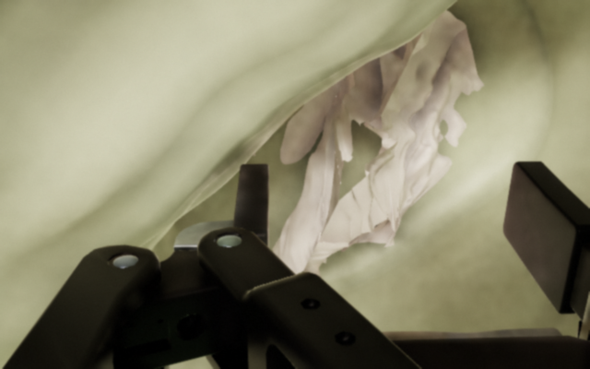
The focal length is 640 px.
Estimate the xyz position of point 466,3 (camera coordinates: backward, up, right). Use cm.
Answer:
(-24.8, 7.0, 6.6)

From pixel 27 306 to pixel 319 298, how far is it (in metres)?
0.074

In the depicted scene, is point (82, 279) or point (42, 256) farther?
point (42, 256)

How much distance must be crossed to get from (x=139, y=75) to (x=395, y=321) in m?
0.175

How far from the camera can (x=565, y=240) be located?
135mm

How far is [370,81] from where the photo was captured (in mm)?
240

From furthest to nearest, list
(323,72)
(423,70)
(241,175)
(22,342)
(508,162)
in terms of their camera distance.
(508,162) → (423,70) → (241,175) → (323,72) → (22,342)

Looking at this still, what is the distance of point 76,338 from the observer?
9.1cm

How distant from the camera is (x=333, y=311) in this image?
90mm

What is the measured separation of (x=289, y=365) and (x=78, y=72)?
0.059 m

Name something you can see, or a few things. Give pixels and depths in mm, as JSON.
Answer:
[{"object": "paper towel", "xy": [385, 96], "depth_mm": 231}]

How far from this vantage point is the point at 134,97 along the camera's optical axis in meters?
0.114

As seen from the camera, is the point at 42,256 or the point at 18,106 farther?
the point at 42,256

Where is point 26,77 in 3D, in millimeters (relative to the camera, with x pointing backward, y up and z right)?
(-100, 17, -42)

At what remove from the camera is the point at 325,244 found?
0.821 feet

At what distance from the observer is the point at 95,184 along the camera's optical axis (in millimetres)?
121

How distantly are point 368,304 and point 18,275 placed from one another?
16.9 centimetres

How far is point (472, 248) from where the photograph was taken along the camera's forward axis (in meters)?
0.257
